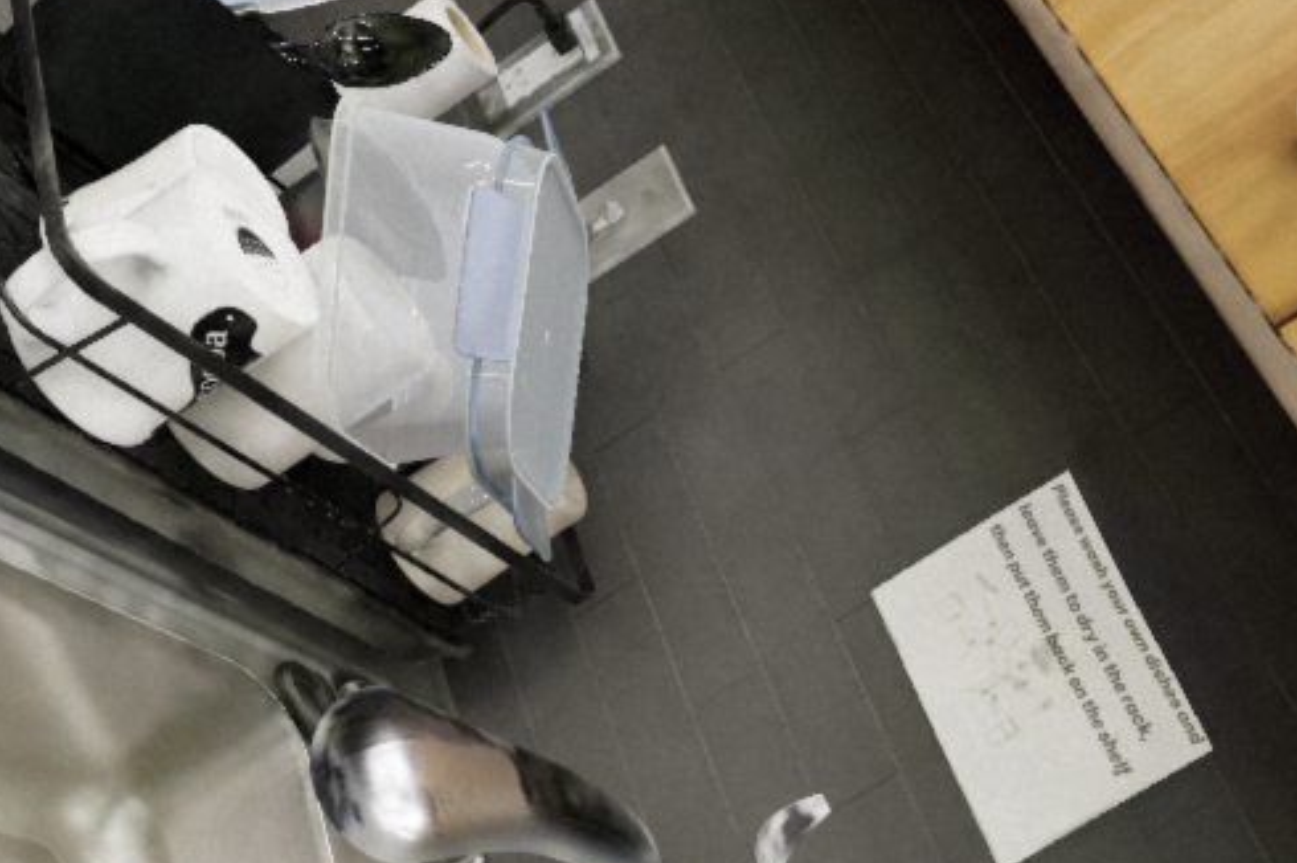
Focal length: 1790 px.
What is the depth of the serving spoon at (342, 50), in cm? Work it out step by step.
Physical size ≈ 9.0 cm
Edges: (280, 50), (449, 50)
Apparent size = 449 − 280 = 169 px
Depth = focal length × physical size ÷ apparent size = 1790 × 9.0 ÷ 169 = 95.3 cm
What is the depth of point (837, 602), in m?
1.001
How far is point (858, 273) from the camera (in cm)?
108.9
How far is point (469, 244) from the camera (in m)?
0.829
